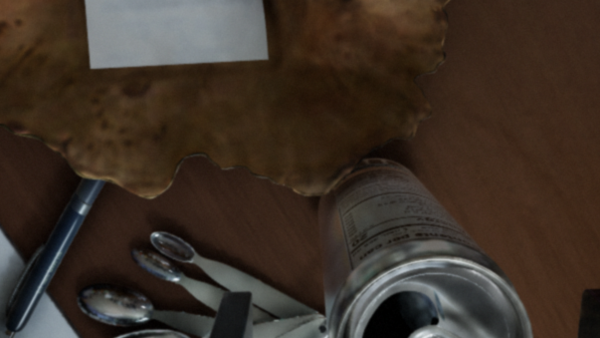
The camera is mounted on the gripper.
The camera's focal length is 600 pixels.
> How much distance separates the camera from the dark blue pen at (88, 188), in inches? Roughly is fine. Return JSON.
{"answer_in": 12}
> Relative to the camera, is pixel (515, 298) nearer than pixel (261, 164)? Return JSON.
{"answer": true}
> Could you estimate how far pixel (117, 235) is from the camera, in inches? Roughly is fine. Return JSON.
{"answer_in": 12}
